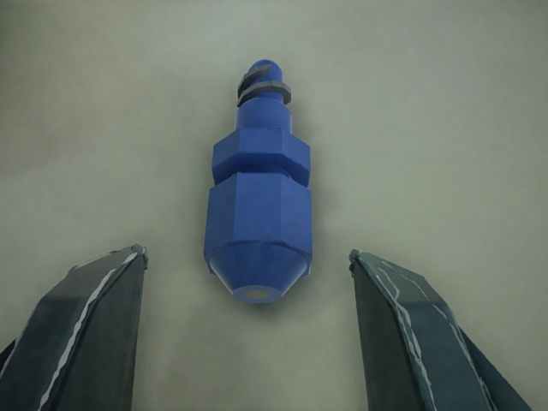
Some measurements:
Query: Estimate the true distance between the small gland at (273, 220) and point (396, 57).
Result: 80 mm
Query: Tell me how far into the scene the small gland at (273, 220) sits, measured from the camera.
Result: 103 mm
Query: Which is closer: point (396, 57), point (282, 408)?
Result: point (282, 408)
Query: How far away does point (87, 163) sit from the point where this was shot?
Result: 138 mm
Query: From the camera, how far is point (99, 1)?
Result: 171 mm
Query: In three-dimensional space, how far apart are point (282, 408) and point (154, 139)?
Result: 76 mm
